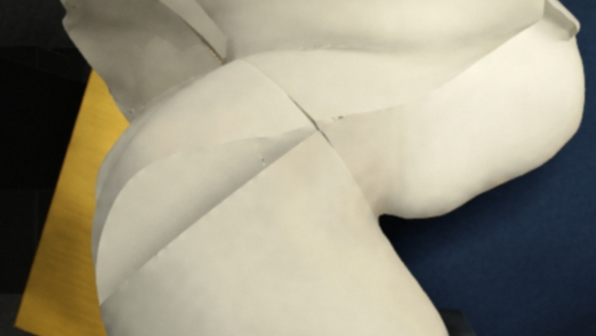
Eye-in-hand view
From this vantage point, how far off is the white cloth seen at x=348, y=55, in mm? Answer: 156 mm
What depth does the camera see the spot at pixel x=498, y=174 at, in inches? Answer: 5.9 in
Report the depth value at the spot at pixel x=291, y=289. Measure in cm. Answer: 11.5 cm
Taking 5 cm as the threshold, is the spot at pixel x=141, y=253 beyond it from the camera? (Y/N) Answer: Y
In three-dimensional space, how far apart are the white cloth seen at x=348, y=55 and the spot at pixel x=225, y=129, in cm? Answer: 4.2 cm
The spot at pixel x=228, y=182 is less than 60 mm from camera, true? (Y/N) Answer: N
